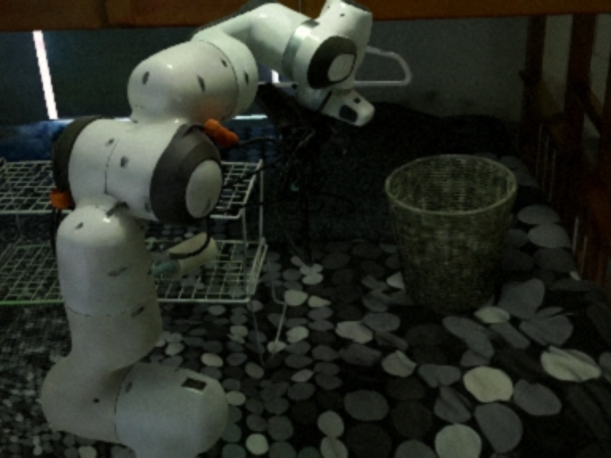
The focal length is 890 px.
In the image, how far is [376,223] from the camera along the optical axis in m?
2.240

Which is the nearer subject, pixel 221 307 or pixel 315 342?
pixel 315 342

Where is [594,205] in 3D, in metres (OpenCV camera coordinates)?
(0.671, -0.054, 2.060)

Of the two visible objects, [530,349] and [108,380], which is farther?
[530,349]

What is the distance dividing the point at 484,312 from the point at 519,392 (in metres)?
0.272

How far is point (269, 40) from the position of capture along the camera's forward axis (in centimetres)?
132.8

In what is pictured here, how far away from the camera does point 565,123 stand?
248.6 cm

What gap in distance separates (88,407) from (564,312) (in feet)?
3.570

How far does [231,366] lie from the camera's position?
6.021 feet

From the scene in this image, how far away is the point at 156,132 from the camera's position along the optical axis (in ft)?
3.399

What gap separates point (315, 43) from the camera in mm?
1301

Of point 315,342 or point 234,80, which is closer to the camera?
point 234,80

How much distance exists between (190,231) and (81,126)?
1.293 meters

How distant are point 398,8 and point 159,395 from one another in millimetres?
951

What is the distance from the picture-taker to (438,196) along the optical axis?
6.807ft

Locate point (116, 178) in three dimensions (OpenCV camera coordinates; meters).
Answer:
(-0.216, -0.057, 1.029)

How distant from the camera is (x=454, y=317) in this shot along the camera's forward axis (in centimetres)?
191.9
